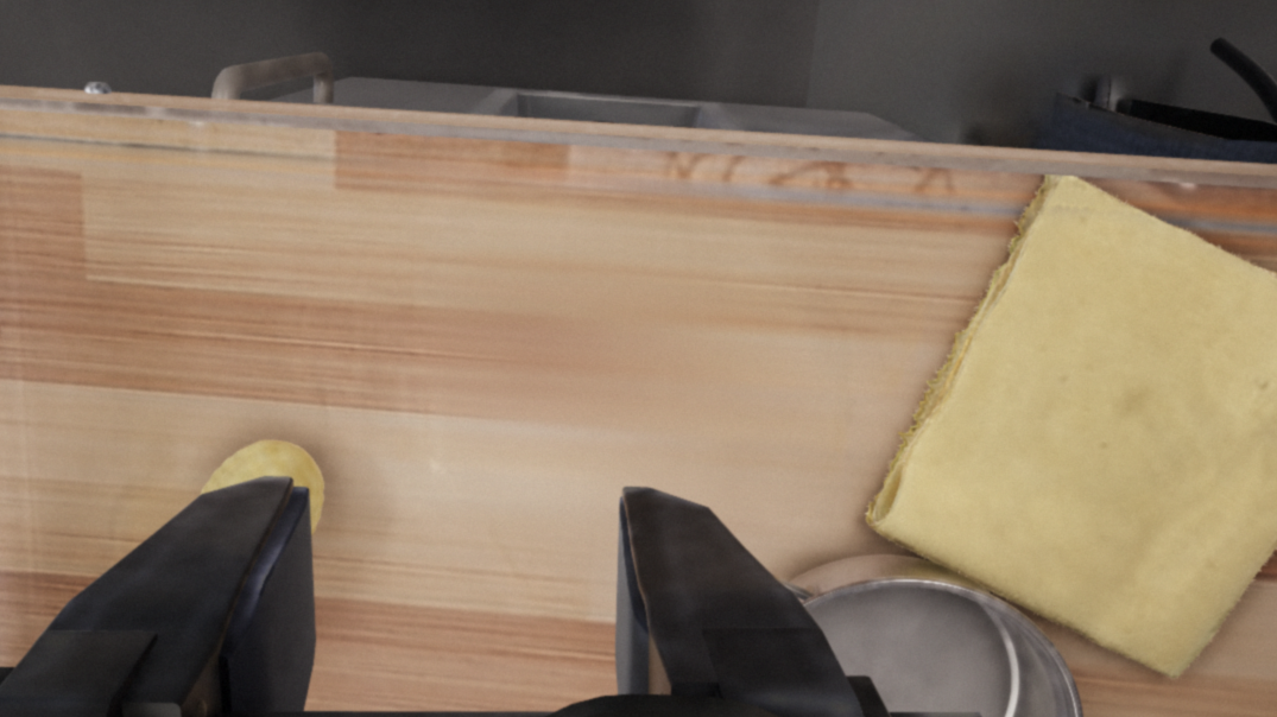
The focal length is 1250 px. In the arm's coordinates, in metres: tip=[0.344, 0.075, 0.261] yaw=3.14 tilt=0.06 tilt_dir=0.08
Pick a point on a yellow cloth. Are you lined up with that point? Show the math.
Yellow cloth: at (1097, 408)
Going straight down, the gripper lands at: (542, 258)
Error right in the image ≈ 0.151 m
Error up in the image ≈ -0.039 m
Image right, in the arm's axes = (cos(yaw), sin(yaw)) = (cos(3.14), sin(3.14)) = (-1.000, 0.002)
Image up, in the arm's axes = (-sin(yaw), cos(yaw)) = (-0.002, -1.000)
Move = error right × image right + error up × image up = 0.151 × (-1.000, 0.002) + (-0.039) × (-0.002, -1.000) = (-0.151, 0.039) m
New position = tip + move = (0.344, 0.075) + (-0.151, 0.039) = (0.193, 0.114) m
Length of the move = √((-0.151)² + 0.039²) = 0.156 m
Lined up (within 0.02 m)? 0.156 ≥ 0.02, so no
